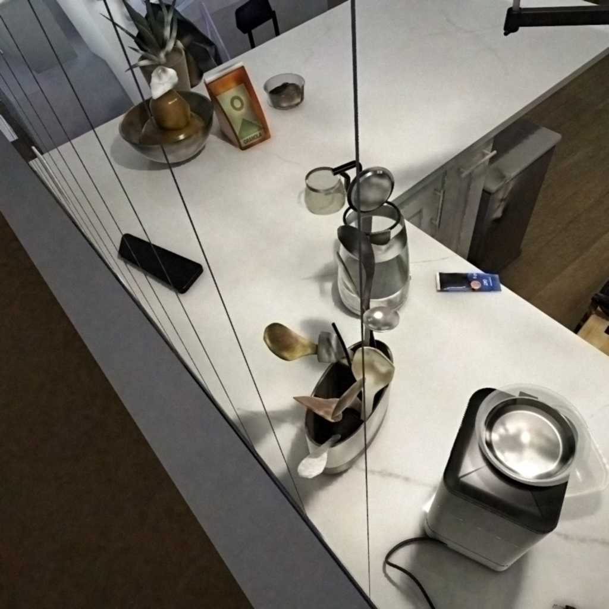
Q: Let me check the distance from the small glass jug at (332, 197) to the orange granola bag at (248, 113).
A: 421 mm
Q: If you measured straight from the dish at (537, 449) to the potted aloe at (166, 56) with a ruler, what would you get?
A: 1527 mm
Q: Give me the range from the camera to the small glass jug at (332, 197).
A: 1248 mm
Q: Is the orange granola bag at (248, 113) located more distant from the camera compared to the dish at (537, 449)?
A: yes
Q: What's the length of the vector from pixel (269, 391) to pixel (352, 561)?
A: 344 mm
